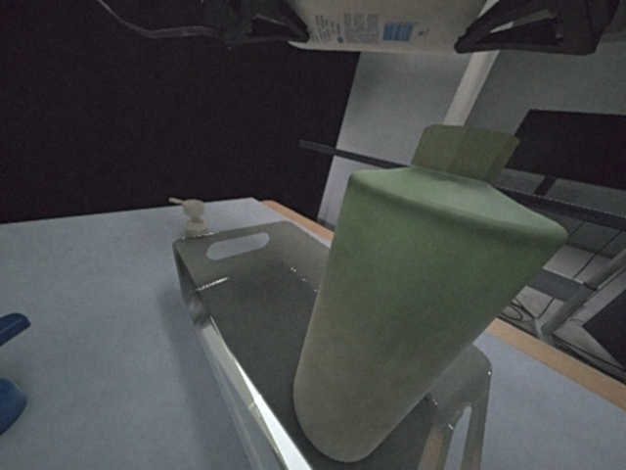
Can you tell if point (x=527, y=45) is more than 300 millimeters away from the camera? Answer in JSON.
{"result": false}
What depth does the camera see the green bottle at (x=416, y=258) at (mm)? Answer in JSON.
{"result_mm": 58}
Is the camera more than 600 millimeters away from point (x=273, y=53)? Answer in JSON.
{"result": true}
Need depth of point (x=557, y=115) from the camera. Report lengths in mm. Answer in JSON.
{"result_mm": 1019}
